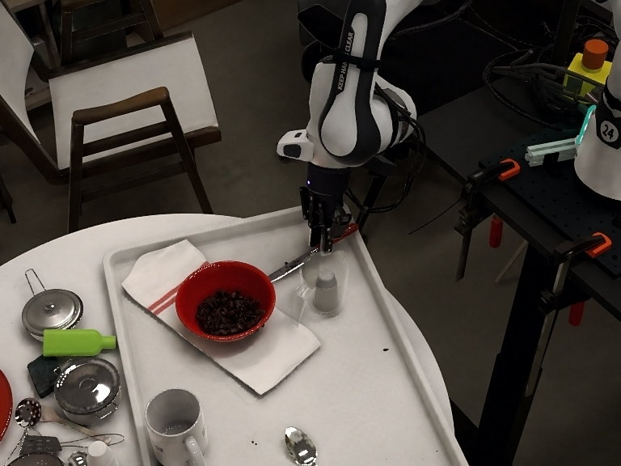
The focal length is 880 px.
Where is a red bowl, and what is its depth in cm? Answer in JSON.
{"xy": [204, 277], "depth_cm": 147.4}
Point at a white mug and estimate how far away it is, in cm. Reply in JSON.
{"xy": [165, 419], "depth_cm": 131.1}
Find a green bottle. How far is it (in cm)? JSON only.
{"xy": [64, 341], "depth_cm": 140.2}
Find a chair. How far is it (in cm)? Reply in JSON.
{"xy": [92, 120], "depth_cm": 208.0}
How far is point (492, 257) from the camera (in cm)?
253.2
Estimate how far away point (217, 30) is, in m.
3.338
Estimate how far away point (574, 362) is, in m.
2.281
